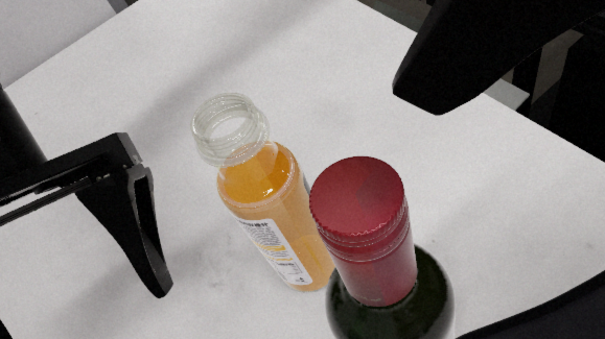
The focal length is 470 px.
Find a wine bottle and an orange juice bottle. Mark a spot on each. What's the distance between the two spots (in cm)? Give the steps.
Wine bottle: pixel (387, 303), depth ≈ 18.2 cm
Orange juice bottle: pixel (294, 242), depth ≈ 31.7 cm
Difference in the image plane ≈ 5.3 cm
Depth difference = 31.7 - 18.2 = 13.5 cm
Distance = sqrt(difference in the image plane^2 + depth difference^2) = sqrt(5.3^2 + 13.5^2) = 14.5 cm
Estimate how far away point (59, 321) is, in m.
0.421
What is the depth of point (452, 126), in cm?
44.6
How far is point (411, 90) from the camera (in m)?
0.146
